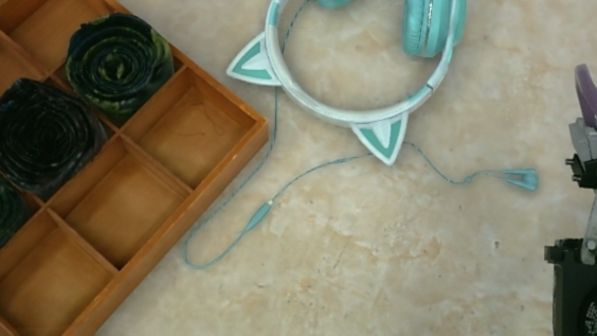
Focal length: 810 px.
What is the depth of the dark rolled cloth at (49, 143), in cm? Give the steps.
Physical size: about 9.1 cm
Opposite edges: (1, 95), (78, 172)
Size in pixels = sqrt((78 - 1)^2 + (172 - 95)^2) = 109 px
Distance from the camera = focal length * physical size / size in pixels = 810 * 9.1 / 109 = 67.6 cm
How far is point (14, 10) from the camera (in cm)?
75.3
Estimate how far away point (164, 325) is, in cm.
67.1
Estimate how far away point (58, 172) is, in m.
0.646
